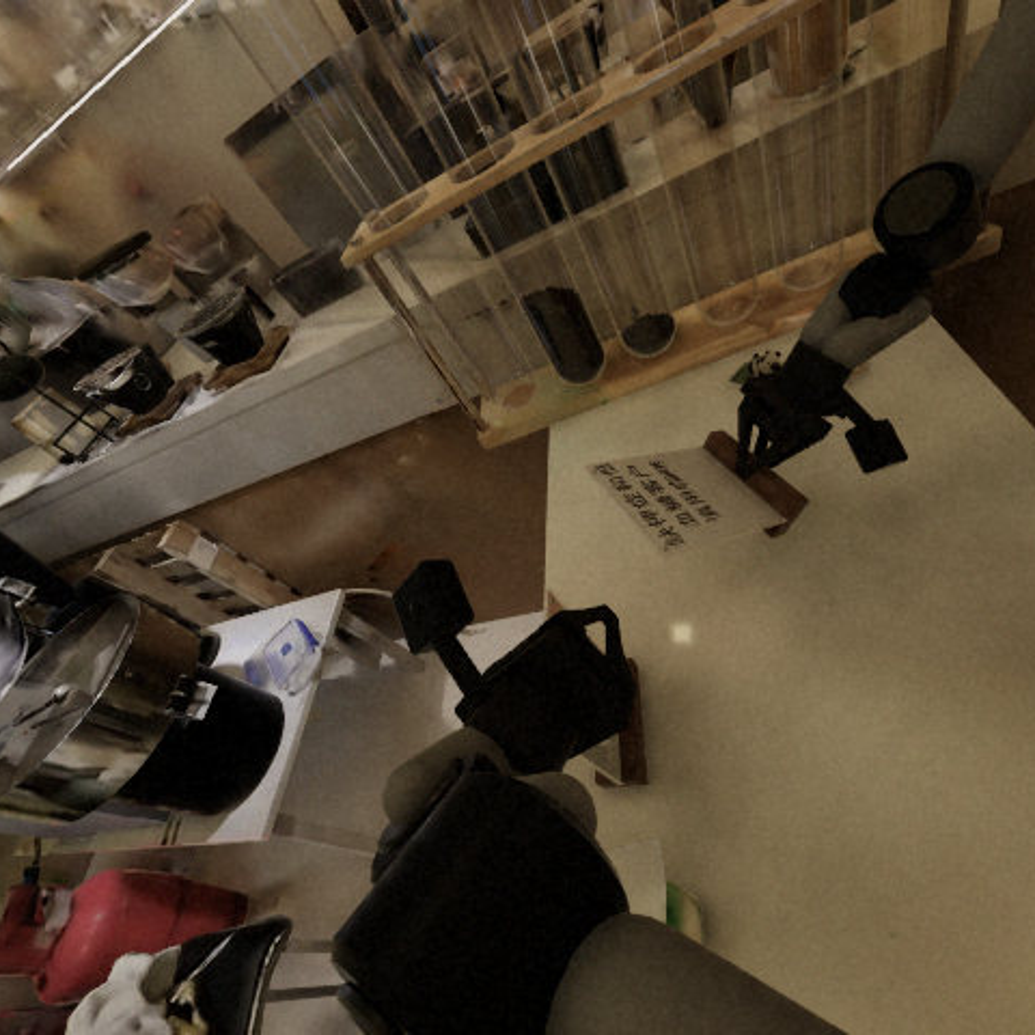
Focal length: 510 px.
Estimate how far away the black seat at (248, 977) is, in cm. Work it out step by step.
Actual span ≈ 18.5 cm
Opposite edges: (235, 927), (261, 1026)
Span in pixels = √((261 - 235)² + (1026 - 927)²) = 102 px
Distance = focal length · actual span / span in pixels = 510 · 18.5 / 102 = 92.5 cm
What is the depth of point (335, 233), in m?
1.28
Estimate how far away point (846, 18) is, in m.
0.71
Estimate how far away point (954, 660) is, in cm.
47.3
